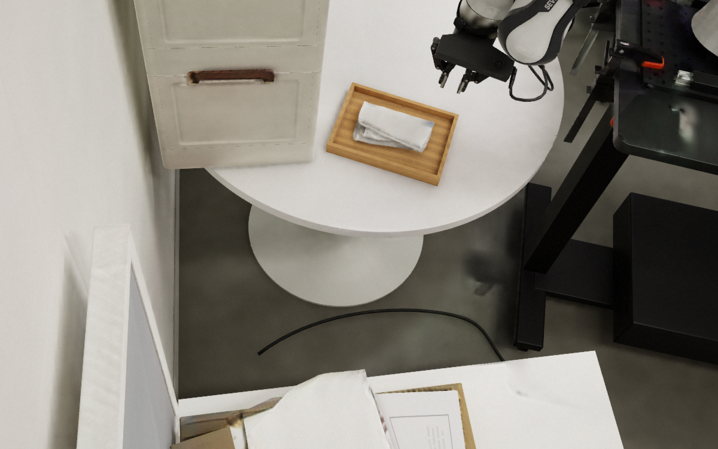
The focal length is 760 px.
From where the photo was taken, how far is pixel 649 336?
2.070 m

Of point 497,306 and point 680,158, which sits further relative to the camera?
point 497,306

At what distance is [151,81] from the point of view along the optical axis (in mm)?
1278

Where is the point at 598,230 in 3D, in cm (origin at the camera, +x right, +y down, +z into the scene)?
(77.5, 2.0, 244.8)

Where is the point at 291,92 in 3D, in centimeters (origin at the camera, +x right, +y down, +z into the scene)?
(-12.1, -23.5, 135.2)

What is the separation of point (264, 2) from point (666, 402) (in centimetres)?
166.6

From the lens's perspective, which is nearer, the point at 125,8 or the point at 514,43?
the point at 514,43

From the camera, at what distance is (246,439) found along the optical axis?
45.02 inches

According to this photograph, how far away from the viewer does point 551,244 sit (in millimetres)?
2096

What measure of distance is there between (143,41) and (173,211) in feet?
3.240

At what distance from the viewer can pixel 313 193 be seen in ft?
4.926

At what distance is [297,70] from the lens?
130.2 centimetres

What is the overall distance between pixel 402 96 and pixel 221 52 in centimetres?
52.9

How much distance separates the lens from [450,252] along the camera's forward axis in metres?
2.341

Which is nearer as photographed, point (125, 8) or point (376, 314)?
point (125, 8)

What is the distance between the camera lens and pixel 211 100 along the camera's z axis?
1340 millimetres

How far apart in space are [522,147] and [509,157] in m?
0.042
